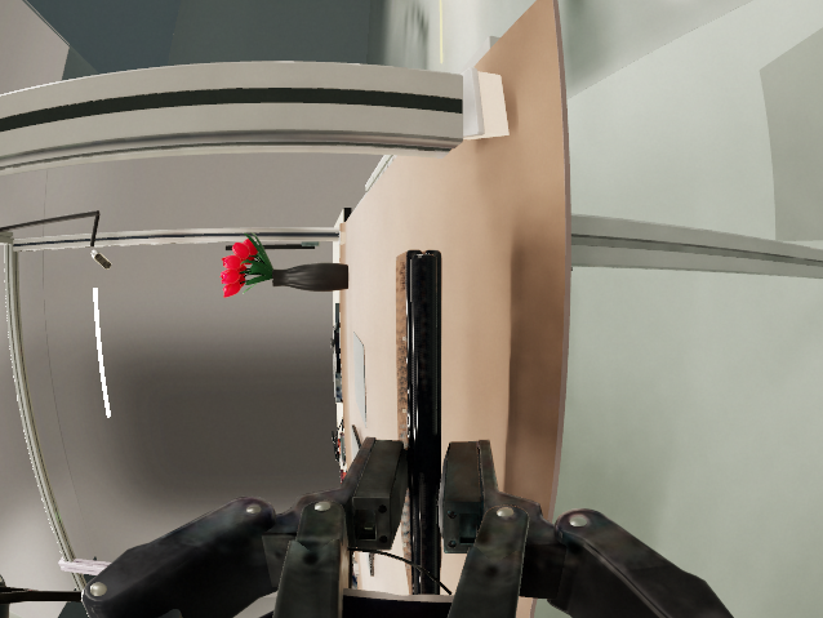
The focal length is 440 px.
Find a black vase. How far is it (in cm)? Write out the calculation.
Location: (320, 281)
Edges: (272, 276), (347, 276)
Apparent size = 347 - 272 = 75 px
Real size ≈ 19.7 cm
Depth = focal length × real size / apparent size = 440 × 19.7 / 75 = 115.6 cm
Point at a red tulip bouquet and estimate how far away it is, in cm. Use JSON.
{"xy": [234, 278], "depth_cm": 101.0}
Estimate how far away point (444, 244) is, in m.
0.312
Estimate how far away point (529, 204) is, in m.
0.188
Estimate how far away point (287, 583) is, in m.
0.071
